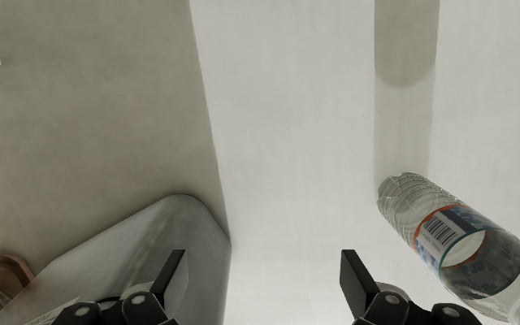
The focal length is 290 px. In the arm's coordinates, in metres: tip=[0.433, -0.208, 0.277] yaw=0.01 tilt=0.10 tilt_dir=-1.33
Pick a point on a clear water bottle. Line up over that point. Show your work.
Clear water bottle: pixel (431, 227)
Where the gripper would land: (258, 159)
Offset right in the image: about 0.147 m
Offset up in the image: about -0.027 m
Image right, in the arm's axes = (cos(yaw), sin(yaw)) = (cos(0.01), sin(0.01)) = (1.000, 0.010)
Image up, in the arm's axes = (-sin(yaw), cos(yaw)) = (-0.010, 1.000)
Move = offset right * image right + offset up * image up = 0.147 * (1.000, 0.010) + (-0.027) * (-0.010, 1.000) = (0.147, -0.026) m
New position = tip + move = (0.433, -0.208) + (0.147, -0.026) = (0.580, -0.234) m
Distance to move = sqrt(0.147^2 + (-0.026)^2) = 0.149 m
Lined up before moving (within 0.02 m)? 0.149 >= 0.02, so no
